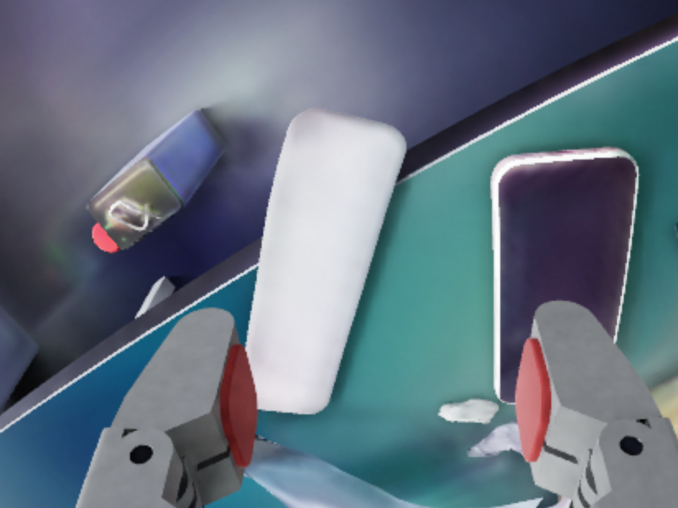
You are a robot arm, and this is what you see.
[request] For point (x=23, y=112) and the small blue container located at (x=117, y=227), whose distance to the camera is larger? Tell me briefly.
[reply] It's point (x=23, y=112).
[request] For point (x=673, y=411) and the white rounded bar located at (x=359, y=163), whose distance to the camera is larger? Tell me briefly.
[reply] It's point (x=673, y=411).
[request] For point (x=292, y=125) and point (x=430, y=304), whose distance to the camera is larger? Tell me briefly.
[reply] It's point (x=430, y=304).
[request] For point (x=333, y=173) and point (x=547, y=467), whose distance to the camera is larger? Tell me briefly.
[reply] It's point (x=333, y=173).
